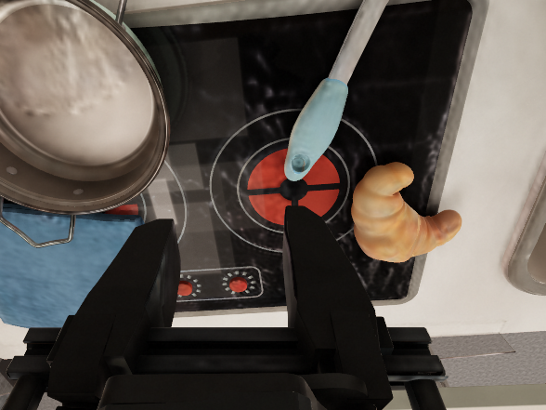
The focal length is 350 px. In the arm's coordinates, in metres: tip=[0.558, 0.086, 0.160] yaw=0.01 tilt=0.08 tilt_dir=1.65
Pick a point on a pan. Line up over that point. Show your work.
Pan: pixel (19, 75)
Going straight down, the gripper lands at: (236, 151)
Gap right in the picture ≈ -0.097 m
Gap up in the picture ≈ 0.038 m
Picture right, in the arm's axes = (cos(yaw), sin(yaw)) = (cos(0.01), sin(0.01)) = (1.000, 0.010)
Picture up, in the arm's axes = (-sin(yaw), cos(yaw)) = (-0.010, 1.000)
Move = gap right * picture right + gap up * picture up = -0.097 * (1.000, 0.010) + 0.038 * (-0.010, 1.000) = (-0.097, 0.037) m
Target = tip + move = (0.558, 0.086) + (-0.097, 0.037) = (0.461, 0.123) m
Distance to move = sqrt((-0.097)^2 + 0.037^2) = 0.104 m
Lined up to begin with (within 0.02 m)? 0.104 >= 0.02, so no
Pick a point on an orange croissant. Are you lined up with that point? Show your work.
Orange croissant: pixel (377, 201)
Going straight down, the gripper lands at: (236, 151)
Gap right in the picture ≈ 0.070 m
Gap up in the picture ≈ -0.019 m
Picture right, in the arm's axes = (cos(yaw), sin(yaw)) = (cos(0.01), sin(0.01)) = (1.000, 0.010)
Picture up, in the arm's axes = (-sin(yaw), cos(yaw)) = (-0.010, 1.000)
Move = gap right * picture right + gap up * picture up = 0.070 * (1.000, 0.010) + (-0.019) * (-0.010, 1.000) = (0.070, -0.018) m
Target = tip + move = (0.558, 0.086) + (0.070, -0.018) = (0.628, 0.068) m
Distance to move = sqrt(0.070^2 + (-0.018)^2) = 0.072 m
Lined up (within 0.02 m)? 0.072 >= 0.02, so no
